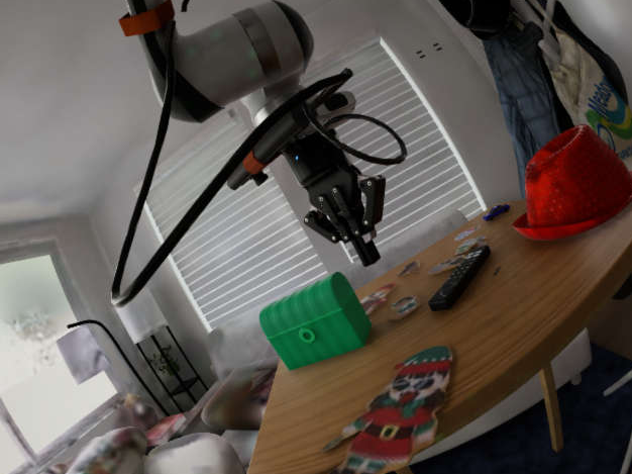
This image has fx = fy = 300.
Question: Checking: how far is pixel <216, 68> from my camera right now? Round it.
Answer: About 25 cm from the camera.

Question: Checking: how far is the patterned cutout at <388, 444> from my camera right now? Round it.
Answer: About 18 cm from the camera.

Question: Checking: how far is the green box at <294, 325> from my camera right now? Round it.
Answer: About 40 cm from the camera.

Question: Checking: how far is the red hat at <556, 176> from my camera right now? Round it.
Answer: About 28 cm from the camera.

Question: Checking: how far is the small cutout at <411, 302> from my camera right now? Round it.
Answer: About 42 cm from the camera.

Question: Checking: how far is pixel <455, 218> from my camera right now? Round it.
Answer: About 139 cm from the camera.

